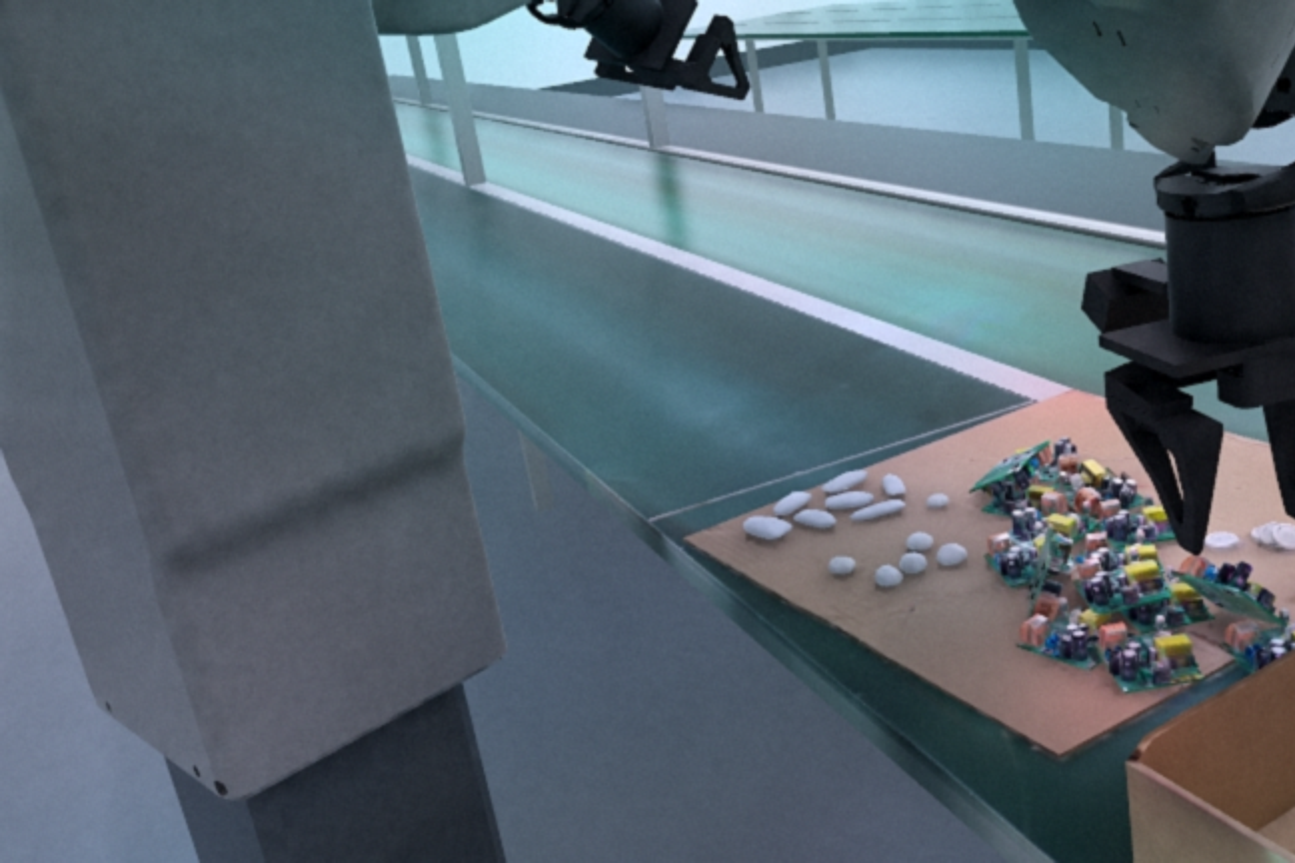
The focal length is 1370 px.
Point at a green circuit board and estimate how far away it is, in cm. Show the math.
Location: (1168, 652)
Opposite edges: (1103, 661), (1192, 646)
Apparent size = sqrt((1192 - 1103)^2 + (661 - 646)^2) = 90 px
Real size: about 4.6 cm
Distance = focal length * real size / apparent size = 1370 * 4.6 / 90 = 70.0 cm
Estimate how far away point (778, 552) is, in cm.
92.1
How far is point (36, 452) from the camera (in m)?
0.63
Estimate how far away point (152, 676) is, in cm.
62.0
